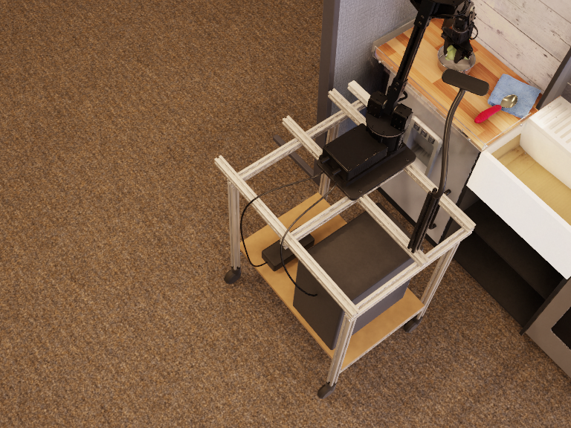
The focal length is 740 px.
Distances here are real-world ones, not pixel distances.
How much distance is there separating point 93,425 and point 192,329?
1.177 ft

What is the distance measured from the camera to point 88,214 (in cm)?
222.5

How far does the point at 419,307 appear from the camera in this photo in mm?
1925

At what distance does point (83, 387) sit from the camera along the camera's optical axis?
194.9cm

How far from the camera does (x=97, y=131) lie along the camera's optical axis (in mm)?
2389

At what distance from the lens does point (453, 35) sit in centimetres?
179.2

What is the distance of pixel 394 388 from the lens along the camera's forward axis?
198.6cm

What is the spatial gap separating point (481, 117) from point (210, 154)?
0.915 meters

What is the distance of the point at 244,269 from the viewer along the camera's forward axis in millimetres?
2152

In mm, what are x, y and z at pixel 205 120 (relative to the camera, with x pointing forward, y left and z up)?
(2431, 263, 307)

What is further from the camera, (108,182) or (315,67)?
(315,67)

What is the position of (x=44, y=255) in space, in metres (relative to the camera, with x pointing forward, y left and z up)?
(2.146, 0.702, -0.122)

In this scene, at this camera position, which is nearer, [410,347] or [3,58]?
[410,347]

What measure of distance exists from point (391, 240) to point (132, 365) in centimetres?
79.0

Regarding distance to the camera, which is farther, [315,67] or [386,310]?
[315,67]

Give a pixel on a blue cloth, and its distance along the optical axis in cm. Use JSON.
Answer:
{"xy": [527, 91], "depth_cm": 184.4}

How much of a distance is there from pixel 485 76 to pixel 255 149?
0.797 meters

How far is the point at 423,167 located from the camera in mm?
2054
